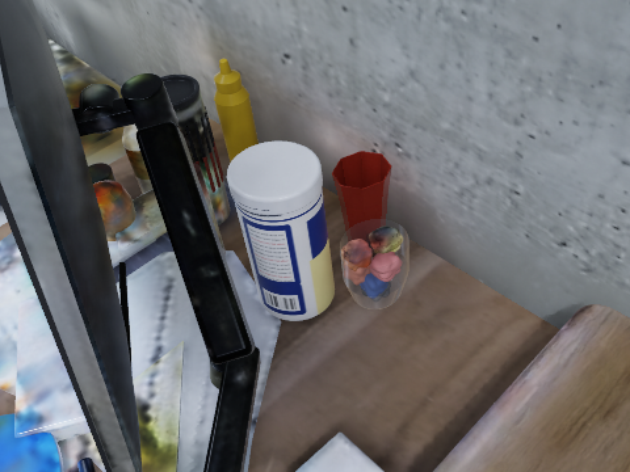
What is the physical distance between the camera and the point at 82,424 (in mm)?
769

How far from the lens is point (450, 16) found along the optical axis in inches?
26.92

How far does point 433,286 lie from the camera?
2.920 ft

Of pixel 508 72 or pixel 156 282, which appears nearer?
pixel 508 72

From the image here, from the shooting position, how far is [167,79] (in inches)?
35.77

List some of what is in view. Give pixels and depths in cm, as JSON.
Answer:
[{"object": "wipes canister", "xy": [263, 184], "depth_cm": 73.2}, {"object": "yellow bottle", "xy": [234, 105], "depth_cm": 99.9}, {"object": "red cup", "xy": [362, 202], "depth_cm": 85.0}]

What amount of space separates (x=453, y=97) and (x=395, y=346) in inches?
12.56

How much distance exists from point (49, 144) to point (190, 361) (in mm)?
468

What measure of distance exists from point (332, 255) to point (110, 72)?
89.2 cm

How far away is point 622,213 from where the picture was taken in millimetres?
653

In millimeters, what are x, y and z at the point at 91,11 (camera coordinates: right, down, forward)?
(-487, -490, 1437)

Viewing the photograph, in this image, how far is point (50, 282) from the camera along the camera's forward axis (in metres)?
0.45

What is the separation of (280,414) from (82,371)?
0.33 meters

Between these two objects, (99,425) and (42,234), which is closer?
(42,234)

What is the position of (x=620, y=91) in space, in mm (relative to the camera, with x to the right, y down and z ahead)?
(280, -133, 581)

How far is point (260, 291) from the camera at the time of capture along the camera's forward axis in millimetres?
863

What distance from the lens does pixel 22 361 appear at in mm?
836

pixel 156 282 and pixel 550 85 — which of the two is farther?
pixel 156 282
